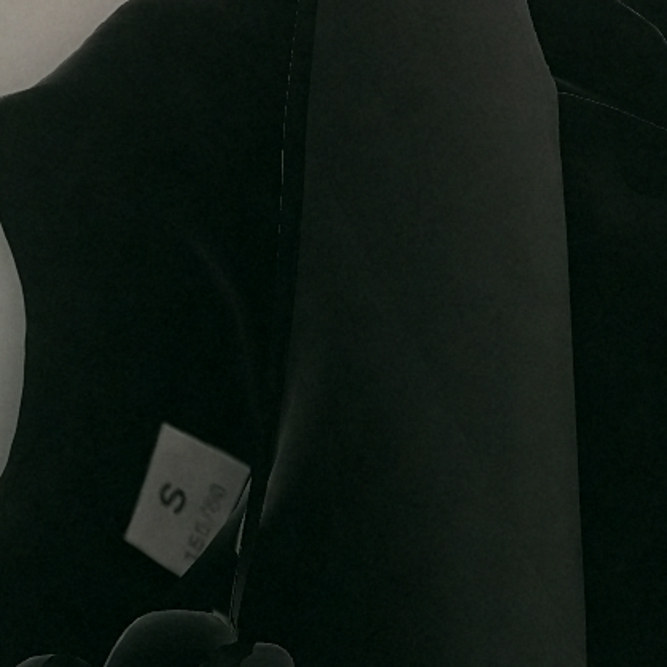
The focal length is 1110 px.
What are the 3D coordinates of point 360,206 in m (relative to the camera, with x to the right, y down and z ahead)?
(0.003, -0.015, 0.130)

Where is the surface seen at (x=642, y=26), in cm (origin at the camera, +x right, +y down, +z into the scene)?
(9.4, -9.4, 33.5)

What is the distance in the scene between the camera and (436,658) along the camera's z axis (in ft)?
0.411

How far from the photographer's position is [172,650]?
0.076 m

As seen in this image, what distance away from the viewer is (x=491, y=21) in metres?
0.230

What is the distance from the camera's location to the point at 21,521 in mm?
183

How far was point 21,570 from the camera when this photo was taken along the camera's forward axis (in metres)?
0.176

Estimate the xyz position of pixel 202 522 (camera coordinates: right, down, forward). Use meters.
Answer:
(-0.023, 0.033, 0.197)

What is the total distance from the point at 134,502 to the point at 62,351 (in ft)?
0.119

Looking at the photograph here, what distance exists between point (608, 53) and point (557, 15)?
2.0cm

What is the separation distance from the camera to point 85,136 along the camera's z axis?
240 mm

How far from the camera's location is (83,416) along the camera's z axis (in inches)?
7.77

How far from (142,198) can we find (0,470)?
67 millimetres

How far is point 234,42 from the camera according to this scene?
290mm

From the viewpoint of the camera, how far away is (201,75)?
0.277 m

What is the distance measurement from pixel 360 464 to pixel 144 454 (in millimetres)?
85

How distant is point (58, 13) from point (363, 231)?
184 mm

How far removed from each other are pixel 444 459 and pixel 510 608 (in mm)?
31
